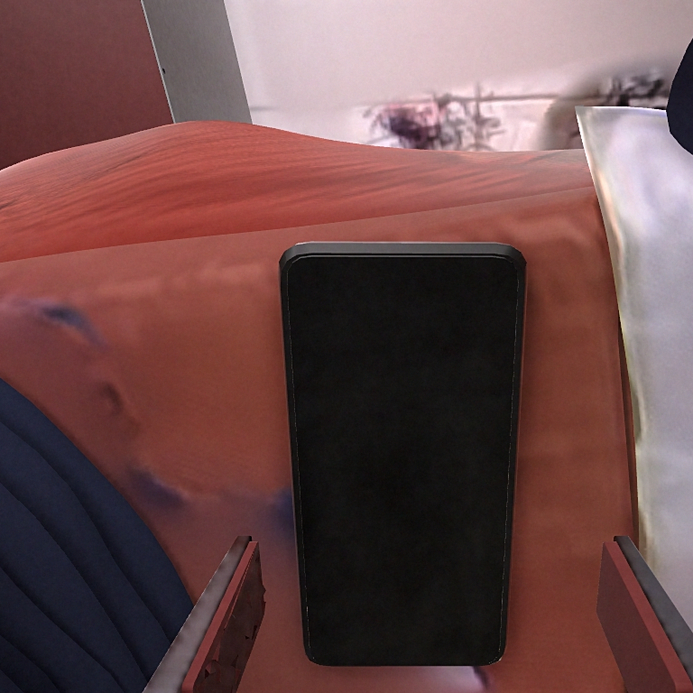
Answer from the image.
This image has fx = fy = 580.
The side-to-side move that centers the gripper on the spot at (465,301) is one centimetre to the right.
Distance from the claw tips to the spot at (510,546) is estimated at four centimetres.
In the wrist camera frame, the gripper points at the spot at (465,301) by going up.
